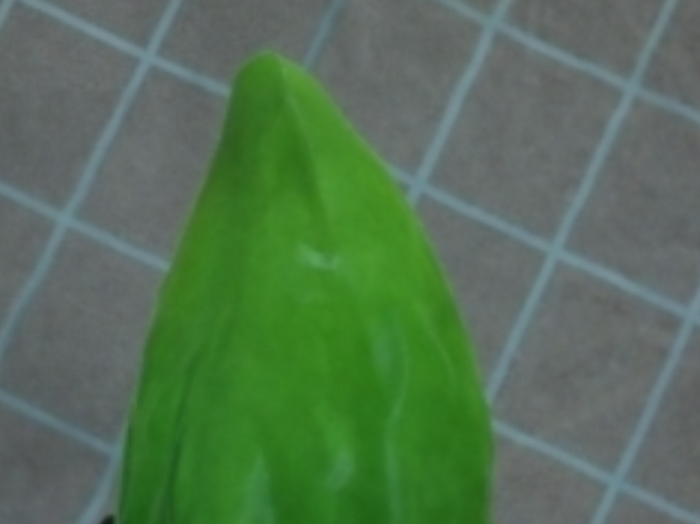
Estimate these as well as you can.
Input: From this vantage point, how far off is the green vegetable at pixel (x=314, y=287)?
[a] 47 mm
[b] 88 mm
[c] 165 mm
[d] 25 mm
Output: [b] 88 mm
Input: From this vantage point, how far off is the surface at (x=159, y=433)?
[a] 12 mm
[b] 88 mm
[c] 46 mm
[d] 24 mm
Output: [b] 88 mm
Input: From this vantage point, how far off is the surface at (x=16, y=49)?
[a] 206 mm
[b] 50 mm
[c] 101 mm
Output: [a] 206 mm
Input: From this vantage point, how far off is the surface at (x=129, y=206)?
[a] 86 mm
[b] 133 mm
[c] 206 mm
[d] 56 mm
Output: [c] 206 mm
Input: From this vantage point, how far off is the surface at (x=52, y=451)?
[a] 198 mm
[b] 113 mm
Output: [a] 198 mm
